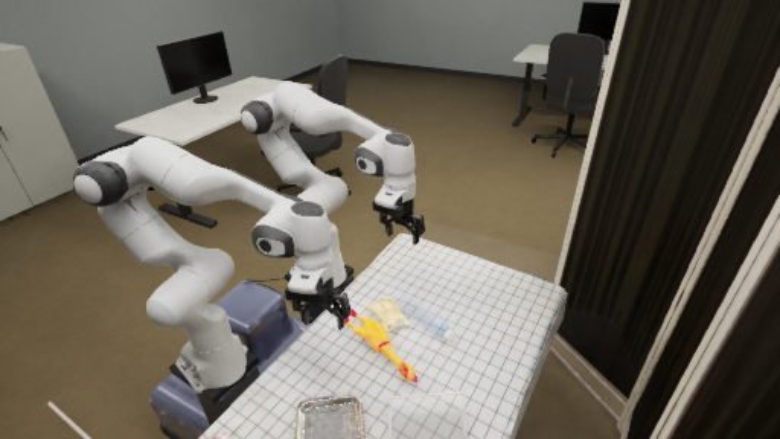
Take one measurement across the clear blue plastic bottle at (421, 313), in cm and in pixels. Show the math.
Real size ≈ 20.0 cm
Edges: (400, 297), (445, 332)
Size in the image = √((445 - 400)² + (332 - 297)²) = 57 px
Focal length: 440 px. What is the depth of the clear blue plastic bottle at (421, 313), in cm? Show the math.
Depth = focal length · real size / size in the image = 440 · 20.0 / 57 = 154.4 cm
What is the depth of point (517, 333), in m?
1.44
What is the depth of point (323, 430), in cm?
116.3
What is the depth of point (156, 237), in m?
1.06
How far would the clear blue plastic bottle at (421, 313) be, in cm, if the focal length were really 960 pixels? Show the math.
Depth = focal length · real size / size in the image = 960 · 20.0 / 57 = 336.8 cm
